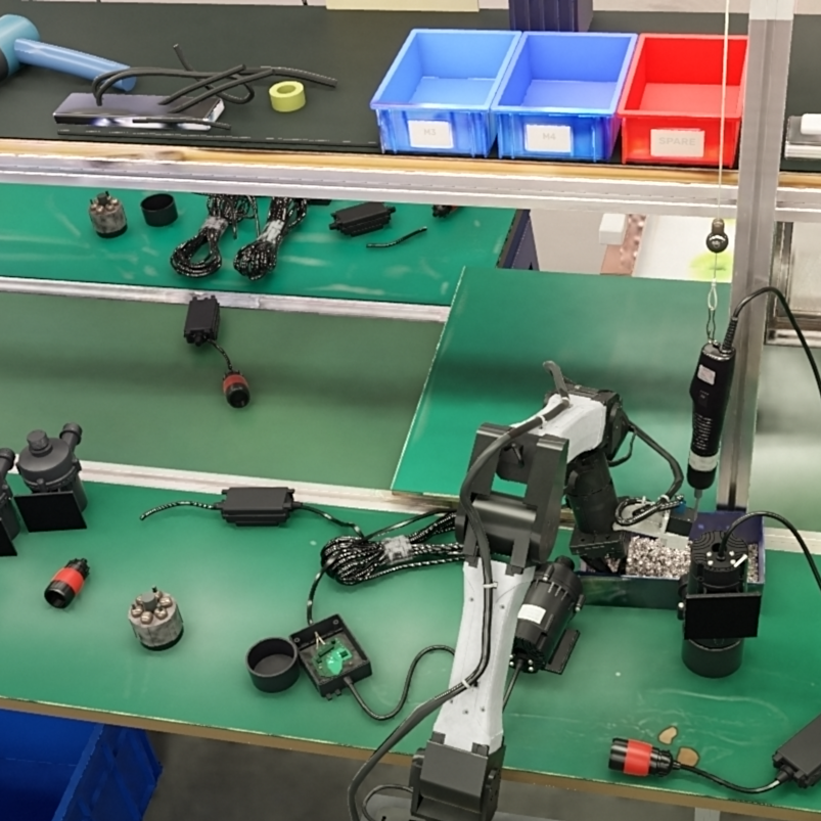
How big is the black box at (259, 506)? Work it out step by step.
True size ≈ 12.5 cm
Opposite edges: (212, 506), (301, 506)
Size in pixels = 301 - 212 = 89 px
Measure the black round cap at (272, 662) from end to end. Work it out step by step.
True size ≈ 7.0 cm
Opposite edges: (264, 638), (282, 690)
Size in pixels = √((282 - 264)² + (690 - 638)²) = 55 px
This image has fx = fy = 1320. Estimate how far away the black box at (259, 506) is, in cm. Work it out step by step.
Distance from the camera = focal length × true size / size in pixels = 1320 × 12.5 / 89 = 185.4 cm
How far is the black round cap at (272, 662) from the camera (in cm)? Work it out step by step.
Distance from the camera = focal length × true size / size in pixels = 1320 × 7.0 / 55 = 168.0 cm
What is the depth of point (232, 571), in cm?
175.9
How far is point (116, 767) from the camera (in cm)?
224.3
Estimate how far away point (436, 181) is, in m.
1.49
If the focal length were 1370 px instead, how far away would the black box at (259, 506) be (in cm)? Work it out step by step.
Distance from the camera = focal length × true size / size in pixels = 1370 × 12.5 / 89 = 192.4 cm
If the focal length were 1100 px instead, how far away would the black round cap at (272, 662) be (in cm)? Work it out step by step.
Distance from the camera = focal length × true size / size in pixels = 1100 × 7.0 / 55 = 140.0 cm
